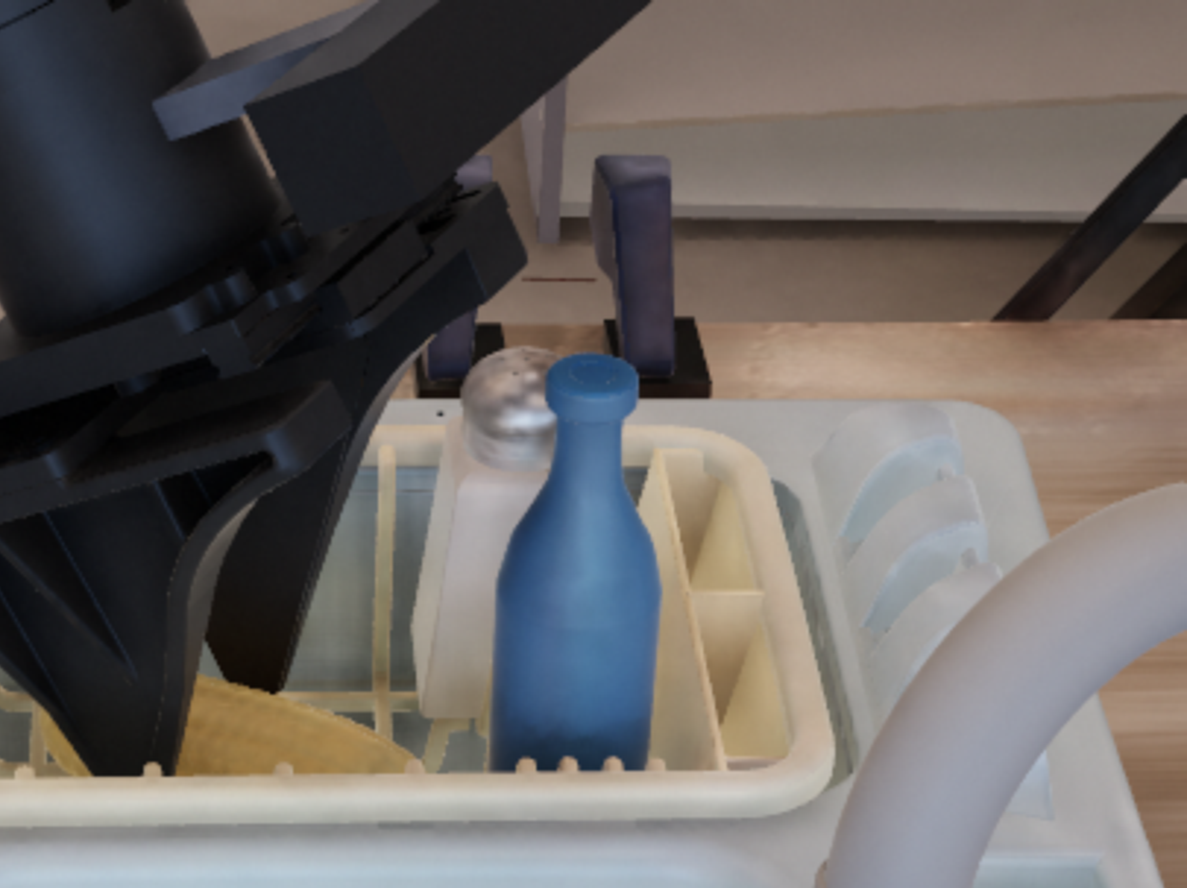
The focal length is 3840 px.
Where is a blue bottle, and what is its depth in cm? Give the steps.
Pixel: (587, 523)
Endpoints: (501, 560), (658, 568)
Apparent size = √((658 - 501)² + (568 - 560)²) = 157 px
Real size ≈ 3.0 cm
Depth = focal length · real size / apparent size = 3840 · 3.0 / 157 = 73.4 cm
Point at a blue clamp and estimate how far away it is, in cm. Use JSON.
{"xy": [614, 215], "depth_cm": 99.7}
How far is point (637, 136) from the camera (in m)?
2.515
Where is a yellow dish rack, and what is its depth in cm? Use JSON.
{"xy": [710, 663], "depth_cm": 78.3}
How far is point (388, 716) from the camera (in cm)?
83.1
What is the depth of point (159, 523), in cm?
72.5
